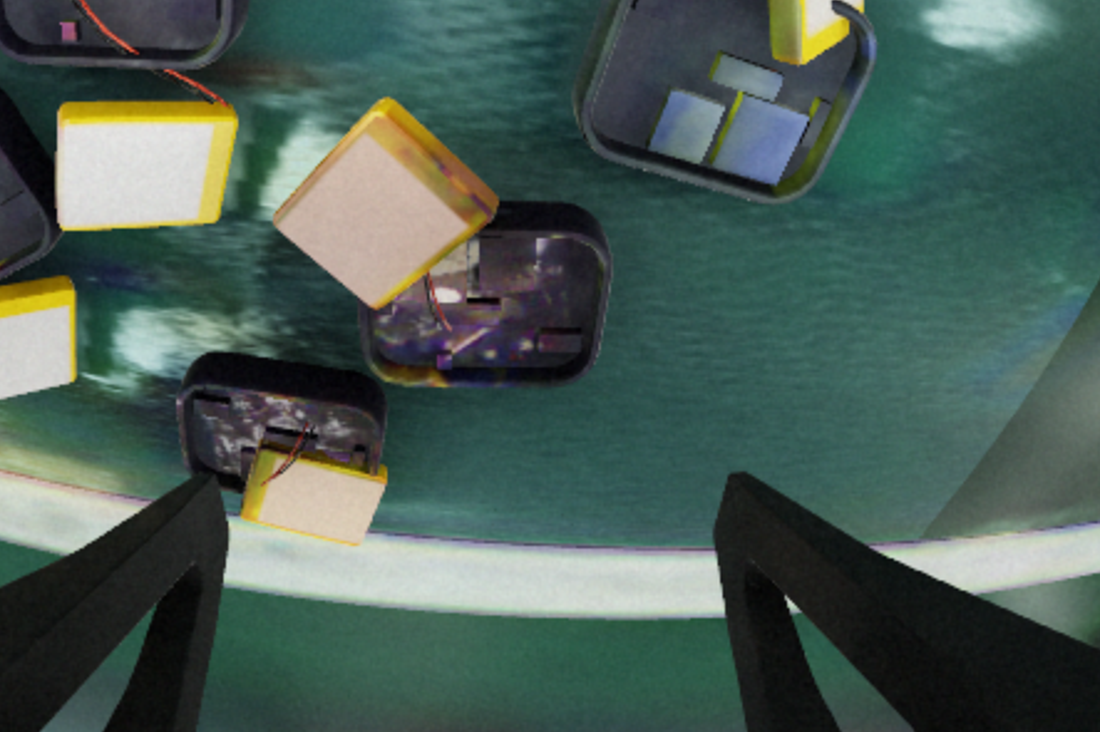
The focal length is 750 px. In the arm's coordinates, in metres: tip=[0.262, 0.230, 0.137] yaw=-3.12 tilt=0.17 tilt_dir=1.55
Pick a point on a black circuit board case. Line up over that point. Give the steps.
Black circuit board case: pixel (296, 460)
Where the gripper would land: (472, 313)
Error right in the picture ≈ -0.042 m
Error up in the picture ≈ -0.044 m
Picture right, in the arm's axes = (cos(yaw), sin(yaw)) = (cos(-3.12), sin(-3.12)) = (-1.000, -0.022)
Picture up, in the arm's axes = (-sin(yaw), cos(yaw)) = (0.022, -1.000)
Move = error right * picture right + error up * picture up = -0.042 * (-1.000, -0.022) + (-0.044) * (0.022, -1.000) = (0.041, 0.045) m
Target = tip + move = (0.262, 0.230) + (0.041, 0.045) = (0.303, 0.275) m
Length of the move = sqrt(0.041^2 + 0.045^2) = 0.061 m
Lined up to begin with (within 0.02 m)? 0.061 >= 0.02, so no
